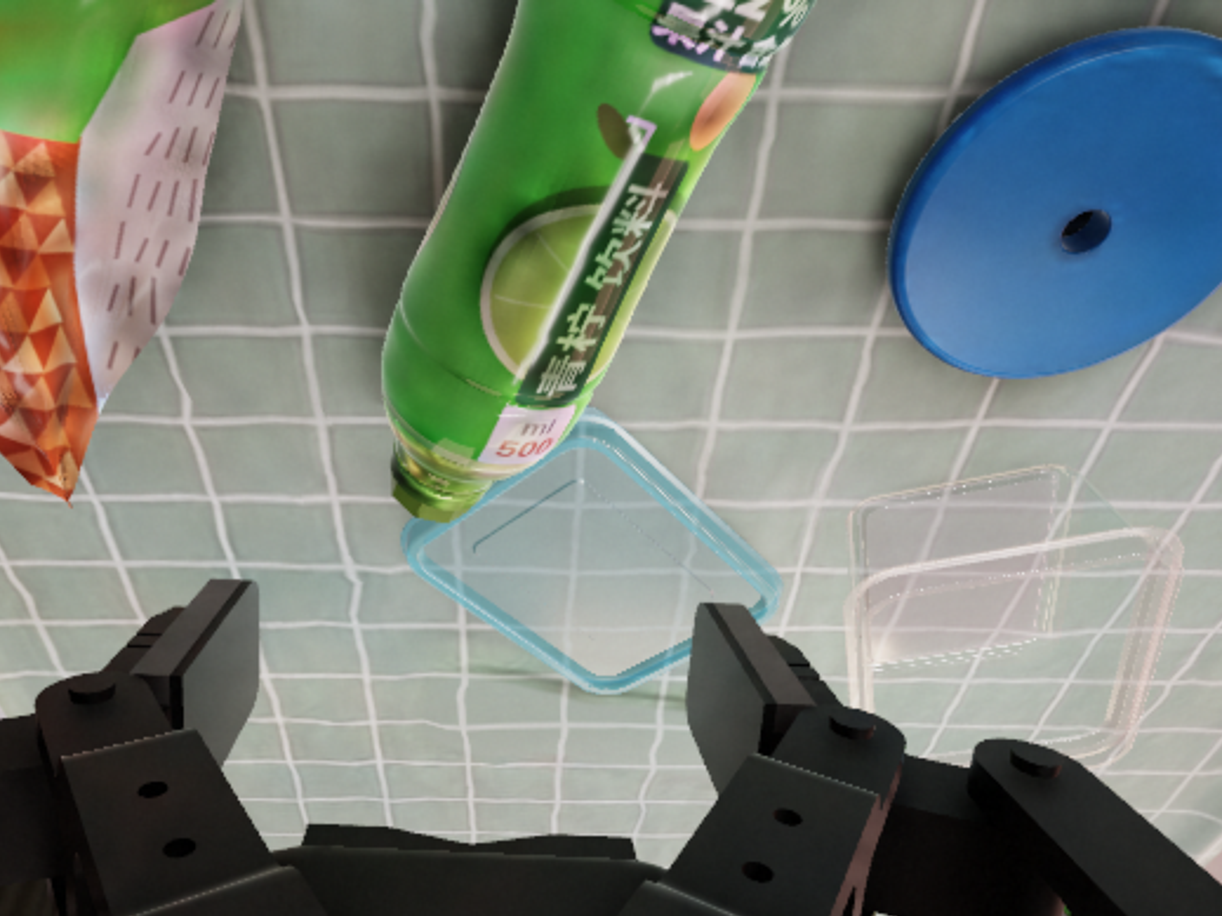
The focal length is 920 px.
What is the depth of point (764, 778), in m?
0.087
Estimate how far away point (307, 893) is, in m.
0.064
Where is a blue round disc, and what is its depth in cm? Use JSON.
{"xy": [999, 173], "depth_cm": 25.9}
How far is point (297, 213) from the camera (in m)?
0.284
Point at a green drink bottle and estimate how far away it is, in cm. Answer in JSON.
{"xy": [552, 198], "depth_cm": 21.7}
